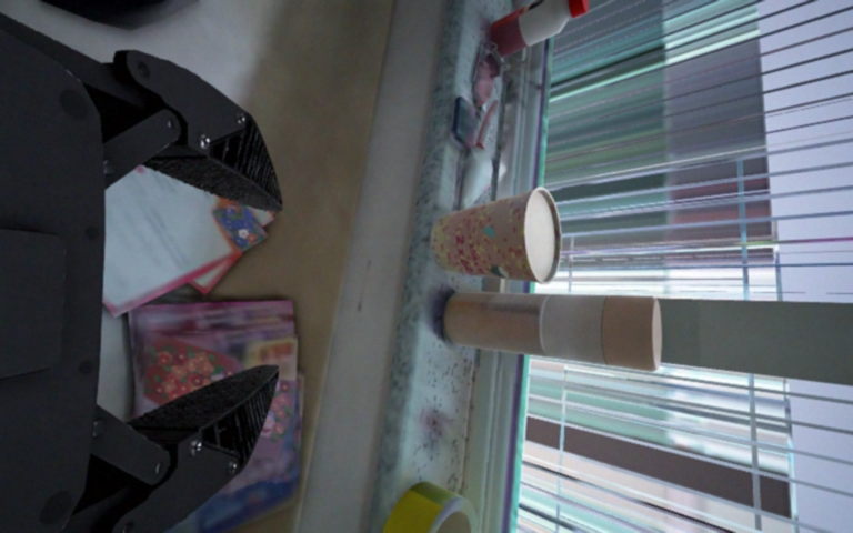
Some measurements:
### How far does the speckled paper cup near (517,243) sit from the gripper fingertips?
20.0 centimeters.

### How far does the dark rectangular block near (465,128) sit from the gripper fingertips?
31.9 centimeters.

### How far does the pink floral packet near (182,309) sit from the gripper fingertips?
22.7 centimeters.

### How far does the beige flask near (572,338) sit from the gripper fingertips?
24.3 centimeters.

### How far does pixel (586,304) sit from the gripper fingertips?
25.2 centimeters.

